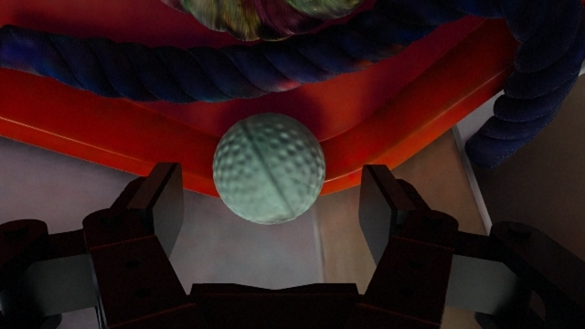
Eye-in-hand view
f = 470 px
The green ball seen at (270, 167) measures 3.8 centimetres across.
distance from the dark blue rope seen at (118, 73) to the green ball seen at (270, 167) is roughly 5.2 centimetres
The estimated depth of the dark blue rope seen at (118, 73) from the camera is 13.3 centimetres.
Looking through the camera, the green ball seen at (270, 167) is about 14.8 centimetres away.
